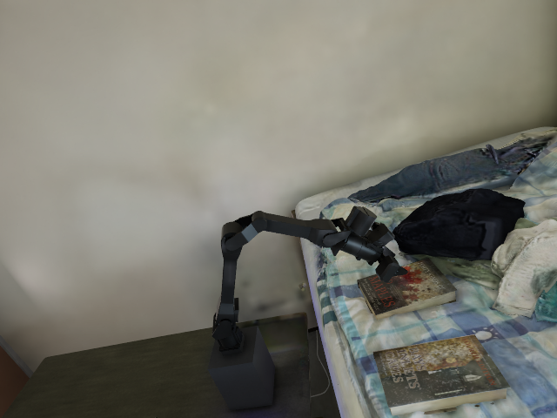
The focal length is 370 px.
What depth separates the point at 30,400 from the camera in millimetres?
1438

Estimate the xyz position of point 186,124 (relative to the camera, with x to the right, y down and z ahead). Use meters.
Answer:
(-0.433, -0.396, 1.727)

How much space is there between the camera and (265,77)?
1.67 metres

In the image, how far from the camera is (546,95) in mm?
1829

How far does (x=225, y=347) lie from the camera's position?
1.09 metres

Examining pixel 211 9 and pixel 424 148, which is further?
pixel 424 148

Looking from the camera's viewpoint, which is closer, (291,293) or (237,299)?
(237,299)

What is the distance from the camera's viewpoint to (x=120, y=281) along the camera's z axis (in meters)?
2.07

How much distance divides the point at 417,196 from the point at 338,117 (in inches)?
21.29

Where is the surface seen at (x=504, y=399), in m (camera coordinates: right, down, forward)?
(0.466, 0.393, 0.756)

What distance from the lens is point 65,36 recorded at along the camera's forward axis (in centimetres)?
152.3

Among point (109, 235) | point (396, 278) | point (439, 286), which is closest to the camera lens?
point (439, 286)

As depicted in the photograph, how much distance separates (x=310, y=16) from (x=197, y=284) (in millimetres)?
1505

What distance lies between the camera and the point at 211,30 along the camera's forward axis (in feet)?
5.13

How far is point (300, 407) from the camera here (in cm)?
110.6

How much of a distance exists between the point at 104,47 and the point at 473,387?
5.725 ft

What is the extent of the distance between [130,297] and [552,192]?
6.871 ft
